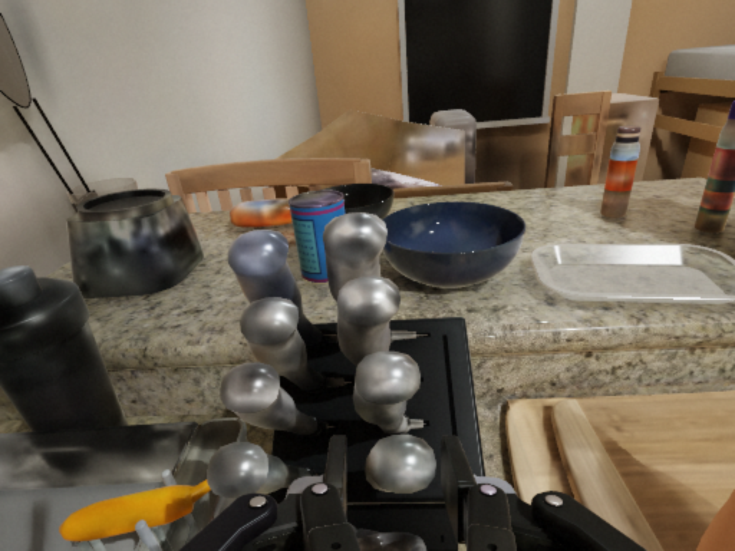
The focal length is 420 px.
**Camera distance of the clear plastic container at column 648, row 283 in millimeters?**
502

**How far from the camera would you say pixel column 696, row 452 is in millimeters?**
388

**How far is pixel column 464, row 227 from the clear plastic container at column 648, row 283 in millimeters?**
240

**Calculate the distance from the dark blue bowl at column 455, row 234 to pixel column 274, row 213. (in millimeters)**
342

